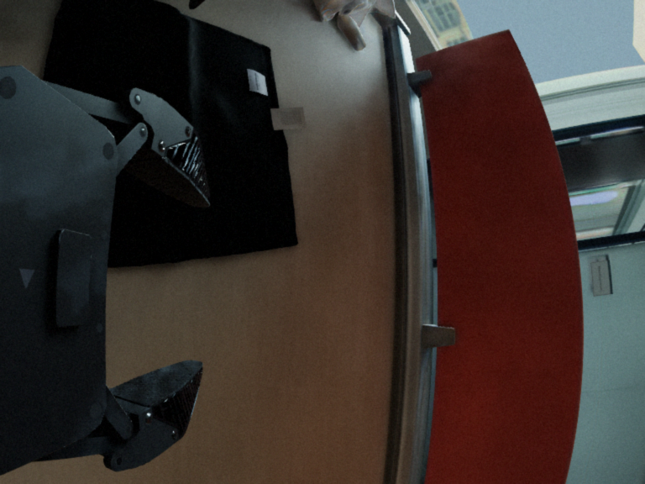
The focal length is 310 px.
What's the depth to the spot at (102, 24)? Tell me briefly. The distance between the lens and the spot at (102, 24) is 21.9cm.
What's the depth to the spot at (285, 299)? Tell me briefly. The distance between the lens and the spot at (285, 299) is 39.8cm.
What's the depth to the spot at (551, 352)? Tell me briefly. The distance between the lens and the spot at (551, 352) is 45.2cm.
